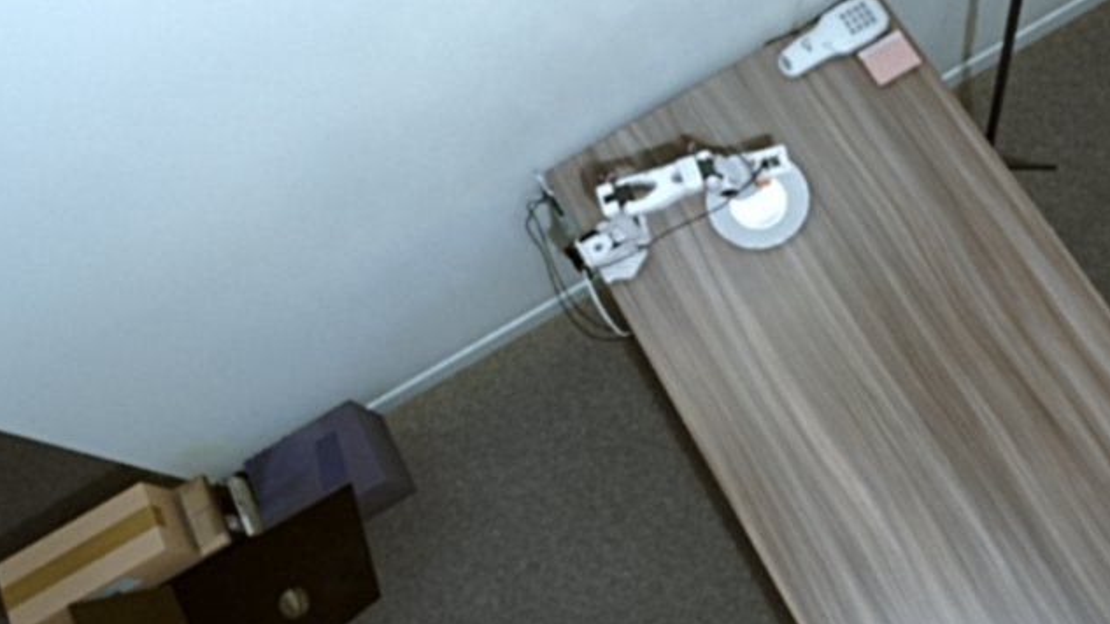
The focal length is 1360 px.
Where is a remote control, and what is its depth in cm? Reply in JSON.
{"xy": [861, 23], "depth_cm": 239.5}
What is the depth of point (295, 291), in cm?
237.4
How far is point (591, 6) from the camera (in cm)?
205.1
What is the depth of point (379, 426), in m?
3.015
